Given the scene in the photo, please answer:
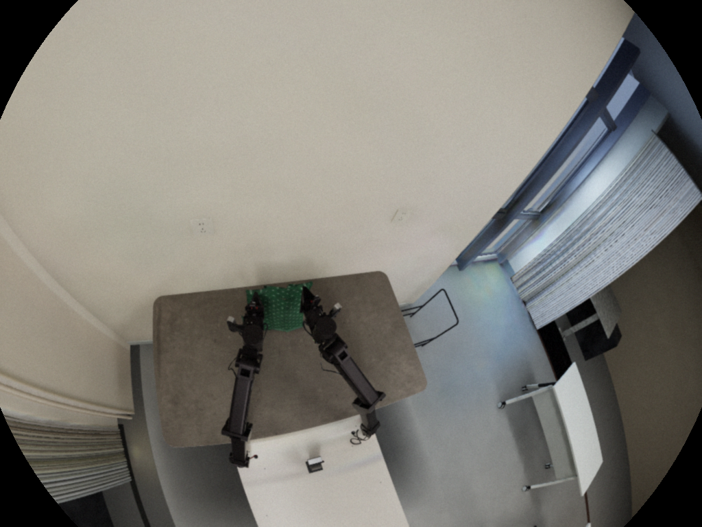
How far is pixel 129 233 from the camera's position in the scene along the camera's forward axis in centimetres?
73.9

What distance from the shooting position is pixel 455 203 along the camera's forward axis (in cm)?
124.1

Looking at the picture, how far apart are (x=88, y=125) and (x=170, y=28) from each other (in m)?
0.347

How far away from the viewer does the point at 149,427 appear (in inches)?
48.30

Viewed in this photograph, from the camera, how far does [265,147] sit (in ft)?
2.289

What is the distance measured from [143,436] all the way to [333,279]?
1849mm

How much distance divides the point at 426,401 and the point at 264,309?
5.565 feet

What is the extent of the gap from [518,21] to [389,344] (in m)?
1.557

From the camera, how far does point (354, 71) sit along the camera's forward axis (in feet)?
1.862

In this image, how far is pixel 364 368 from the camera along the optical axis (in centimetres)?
126.0

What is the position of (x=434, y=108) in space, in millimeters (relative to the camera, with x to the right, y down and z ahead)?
(278, -511, 730)

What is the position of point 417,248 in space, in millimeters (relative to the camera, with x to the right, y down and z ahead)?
(401, -92, 1531)

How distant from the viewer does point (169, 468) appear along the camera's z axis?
3.669ft

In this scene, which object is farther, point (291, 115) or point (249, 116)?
point (291, 115)

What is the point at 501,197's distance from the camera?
1.313m

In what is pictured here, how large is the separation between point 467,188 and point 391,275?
0.805 m

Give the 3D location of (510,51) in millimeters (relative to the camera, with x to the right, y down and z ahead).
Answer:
(529, -705, 547)

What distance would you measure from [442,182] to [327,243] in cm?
60.0

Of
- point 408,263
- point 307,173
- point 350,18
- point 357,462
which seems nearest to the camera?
point 350,18

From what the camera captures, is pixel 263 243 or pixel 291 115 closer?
pixel 291 115

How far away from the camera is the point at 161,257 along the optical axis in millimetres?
913

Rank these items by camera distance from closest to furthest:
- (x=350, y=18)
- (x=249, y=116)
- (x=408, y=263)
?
1. (x=350, y=18)
2. (x=249, y=116)
3. (x=408, y=263)

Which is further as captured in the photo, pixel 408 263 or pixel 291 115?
pixel 408 263
